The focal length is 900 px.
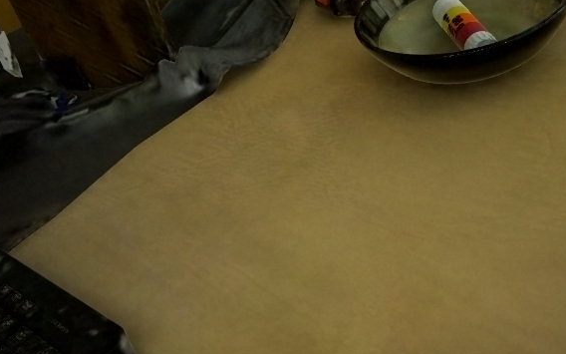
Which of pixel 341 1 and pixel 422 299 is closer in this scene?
pixel 422 299

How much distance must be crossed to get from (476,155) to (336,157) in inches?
4.92

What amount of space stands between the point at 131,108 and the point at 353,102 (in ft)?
0.838

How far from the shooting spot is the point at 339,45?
3.083ft

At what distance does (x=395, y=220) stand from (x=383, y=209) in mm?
19

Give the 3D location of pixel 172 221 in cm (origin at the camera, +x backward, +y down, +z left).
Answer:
(-77.2, 3.8, 9.4)

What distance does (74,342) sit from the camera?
0.639m

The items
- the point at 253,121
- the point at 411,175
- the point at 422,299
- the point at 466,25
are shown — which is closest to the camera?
the point at 422,299

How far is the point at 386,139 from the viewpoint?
770 mm

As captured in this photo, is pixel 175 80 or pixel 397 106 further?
pixel 175 80

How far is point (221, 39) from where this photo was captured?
40.46 inches

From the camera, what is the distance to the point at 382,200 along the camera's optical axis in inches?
27.62

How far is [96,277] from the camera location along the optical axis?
0.742 metres

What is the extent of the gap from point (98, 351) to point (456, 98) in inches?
14.75

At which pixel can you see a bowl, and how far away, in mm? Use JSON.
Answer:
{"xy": [384, 25], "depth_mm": 861}

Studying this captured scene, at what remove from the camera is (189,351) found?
0.634m

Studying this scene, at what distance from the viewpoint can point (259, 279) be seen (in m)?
0.672

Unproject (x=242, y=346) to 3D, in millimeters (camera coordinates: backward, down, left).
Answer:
(-620, 116, 28)
